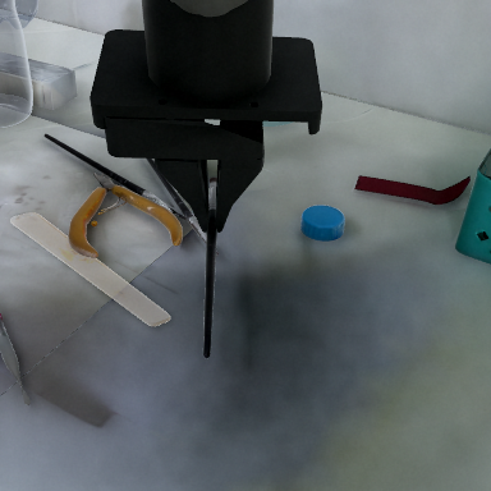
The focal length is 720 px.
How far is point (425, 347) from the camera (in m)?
0.414
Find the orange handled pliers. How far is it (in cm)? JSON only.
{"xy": [93, 203], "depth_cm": 48.4}
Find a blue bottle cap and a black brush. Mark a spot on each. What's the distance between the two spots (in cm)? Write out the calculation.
Blue bottle cap: pixel (324, 230), depth ≈ 48.7 cm
Black brush: pixel (209, 274), depth ≈ 35.9 cm
Offset in the image plane ≈ 6.2 cm
Depth offset = 48.7 − 35.9 = 12.8 cm
Distance = √(offset in the image plane² + depth offset²) = √(6.2² + 12.8²) = 14.2 cm
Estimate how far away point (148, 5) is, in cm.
29.7
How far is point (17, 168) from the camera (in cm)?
52.9
